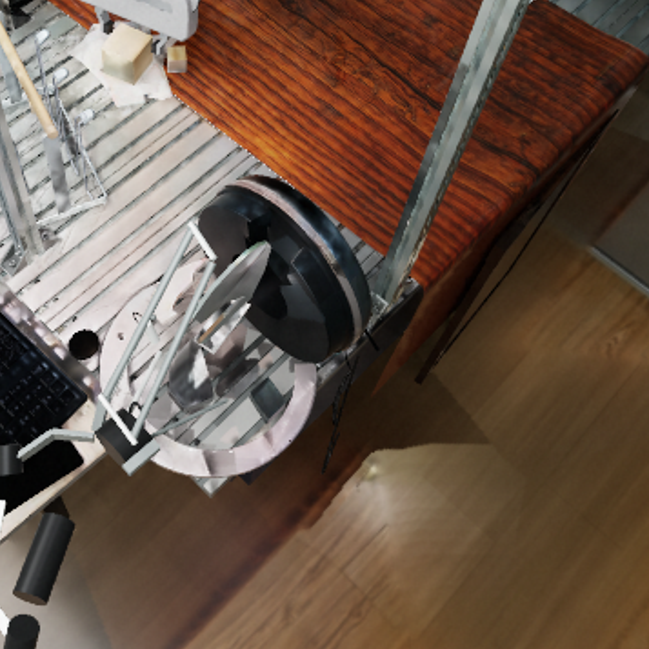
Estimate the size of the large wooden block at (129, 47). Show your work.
True size ≈ 8.3 cm
Opposite edges: (117, 77), (138, 29)
Apparent size = √((138 − 117)² + (77 − 29)²) = 52 px
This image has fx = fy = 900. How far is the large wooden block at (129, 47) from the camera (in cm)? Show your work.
Distance = focal length × true size / apparent size = 900 × 8.3 / 52 = 143.7 cm
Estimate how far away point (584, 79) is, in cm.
146.3
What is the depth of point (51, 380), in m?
1.176
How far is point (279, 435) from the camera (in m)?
1.142
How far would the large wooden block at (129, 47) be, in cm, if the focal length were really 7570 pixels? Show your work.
Distance = focal length × true size / apparent size = 7570 × 8.3 / 52 = 1208.3 cm
